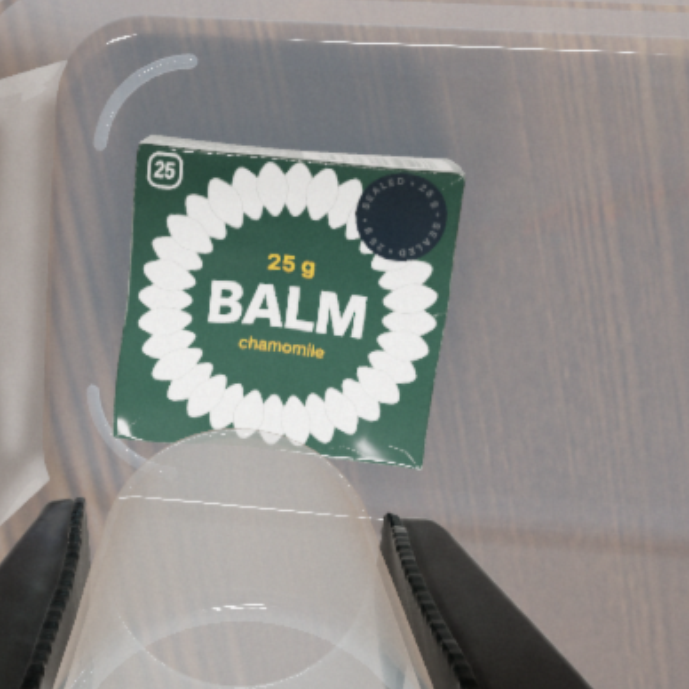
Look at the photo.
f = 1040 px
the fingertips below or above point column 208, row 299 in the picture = below
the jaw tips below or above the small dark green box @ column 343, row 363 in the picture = below
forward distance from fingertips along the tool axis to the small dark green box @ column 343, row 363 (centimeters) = 9.8
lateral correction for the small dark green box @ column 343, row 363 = right
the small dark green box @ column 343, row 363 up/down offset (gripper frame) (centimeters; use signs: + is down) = 4.8
